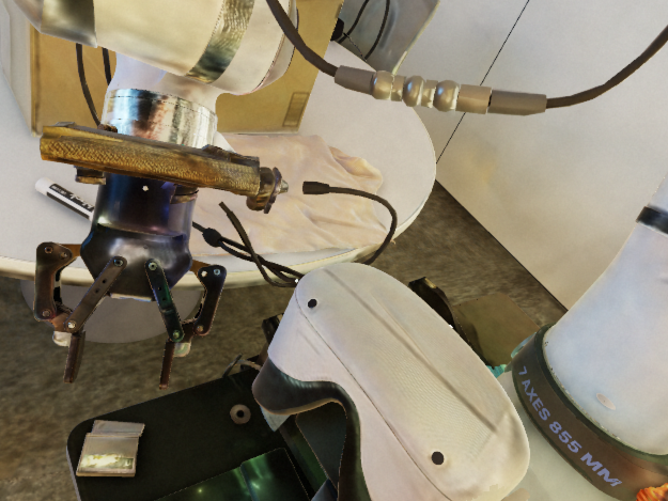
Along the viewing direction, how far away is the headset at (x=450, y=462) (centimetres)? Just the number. 23.3
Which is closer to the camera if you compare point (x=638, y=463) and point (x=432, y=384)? point (x=432, y=384)
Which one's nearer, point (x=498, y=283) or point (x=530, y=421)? point (x=530, y=421)
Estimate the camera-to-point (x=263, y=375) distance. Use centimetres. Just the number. 33.4
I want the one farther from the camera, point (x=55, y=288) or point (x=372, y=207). point (x=372, y=207)
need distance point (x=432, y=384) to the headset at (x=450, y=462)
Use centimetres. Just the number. 4.0
